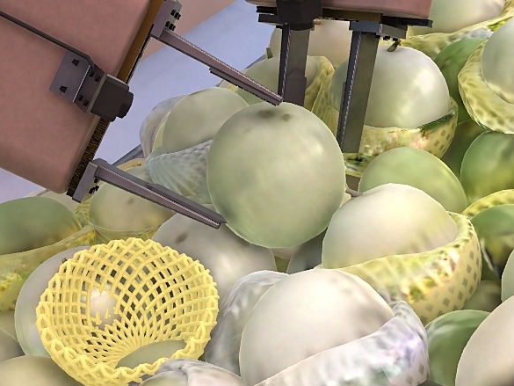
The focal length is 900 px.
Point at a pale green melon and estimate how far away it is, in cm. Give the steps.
Pixel: (275, 187)
Edge pixels: (206, 174), (345, 174)
Size in the image = 345 - 206 = 139 px
Real size ≈ 9.4 cm
Distance = focal length * real size / size in the image = 900 * 9.4 / 139 = 60.9 cm
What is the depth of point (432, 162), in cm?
66.3
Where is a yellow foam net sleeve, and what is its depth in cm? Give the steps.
Pixel: (199, 312)
Edge pixels: (43, 345), (209, 275)
Size in the image = sqrt((209 - 43)^2 + (345 - 275)^2) = 180 px
Real size ≈ 11.2 cm
Distance = focal length * real size / size in the image = 900 * 11.2 / 180 = 56.0 cm
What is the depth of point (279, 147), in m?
0.590
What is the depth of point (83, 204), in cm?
77.2
